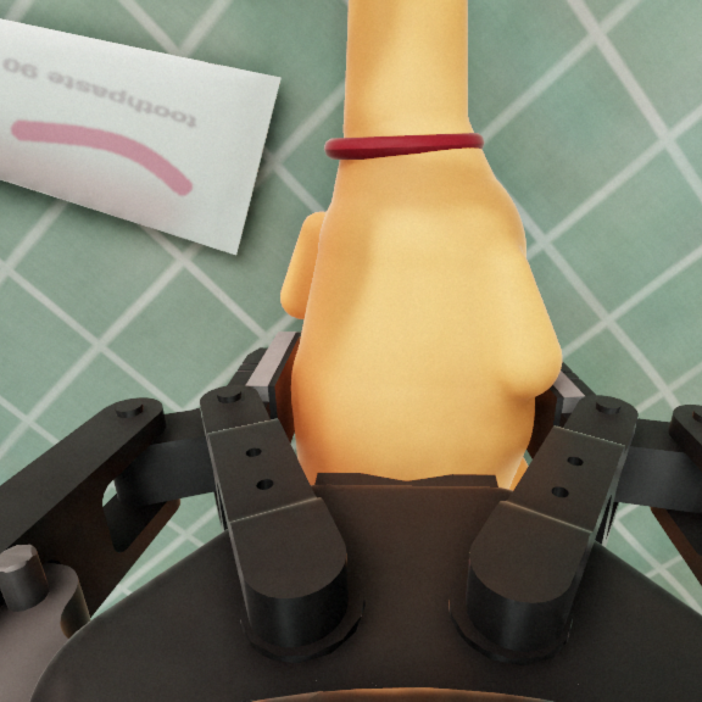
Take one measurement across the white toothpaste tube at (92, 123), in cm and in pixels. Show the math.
Real size ~ 4.7 cm
Opposite edges: (76, 203), (110, 42)
Size in the image = sqrt((110 - 76)**2 + (203 - 42)**2) = 165 px
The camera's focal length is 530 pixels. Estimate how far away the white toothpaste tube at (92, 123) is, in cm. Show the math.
Distance from the camera = focal length * real size / size in the image = 530 * 4.7 / 165 = 15.1 cm
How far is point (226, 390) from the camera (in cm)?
11.2
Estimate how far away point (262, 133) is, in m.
0.159
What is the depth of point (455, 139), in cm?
11.5
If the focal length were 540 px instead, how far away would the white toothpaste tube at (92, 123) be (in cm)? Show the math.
Distance from the camera = focal length * real size / size in the image = 540 * 4.7 / 165 = 15.4 cm
